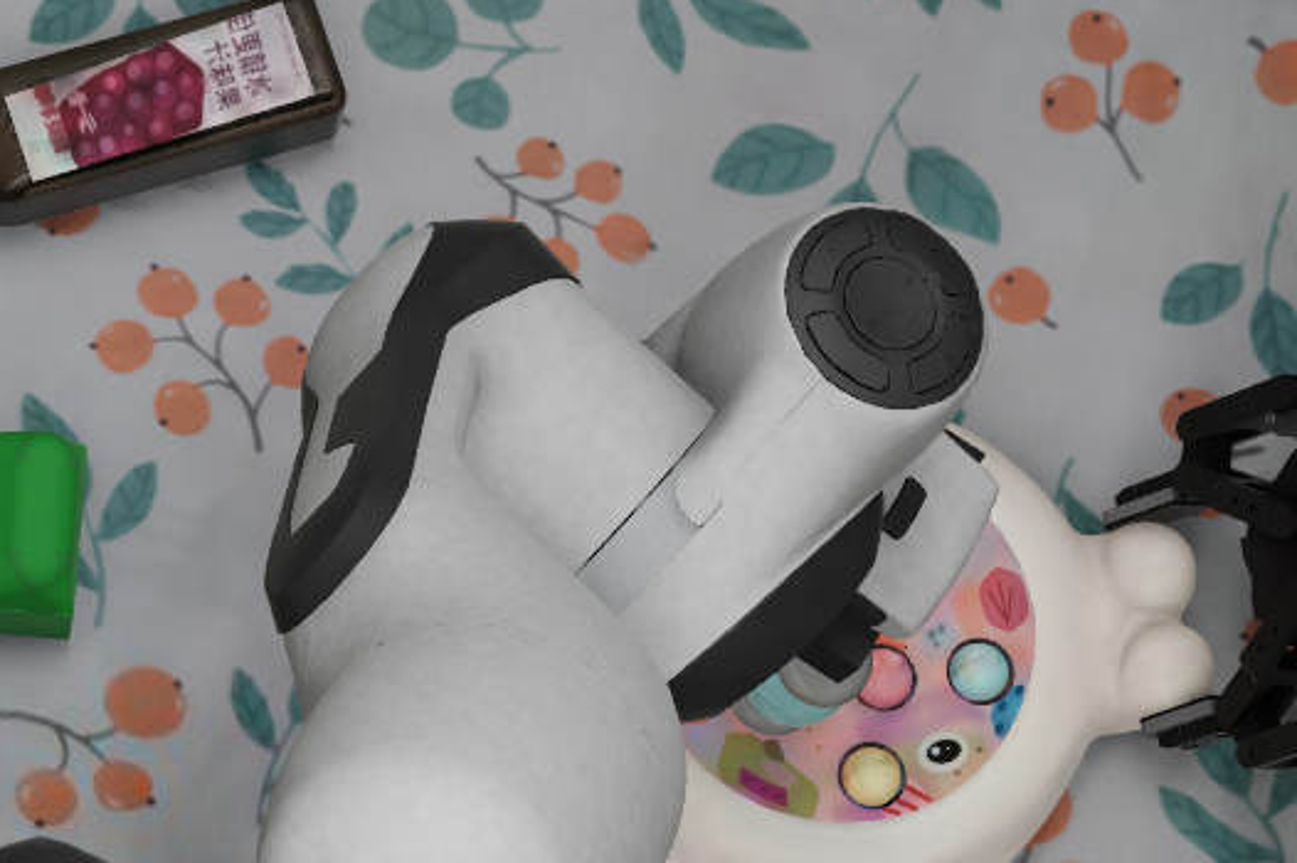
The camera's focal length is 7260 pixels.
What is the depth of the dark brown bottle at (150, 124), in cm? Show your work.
True span ~ 6.0 cm
Endpoints: (125, 35), (167, 184)
Span in the image = sqrt((167 - 125)**2 + (184 - 35)**2) = 155 px
Depth = focal length * true span / span in the image = 7260 * 6.0 / 155 = 281.0 cm
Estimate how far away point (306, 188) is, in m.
2.758
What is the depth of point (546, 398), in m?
2.287
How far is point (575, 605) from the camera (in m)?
2.110
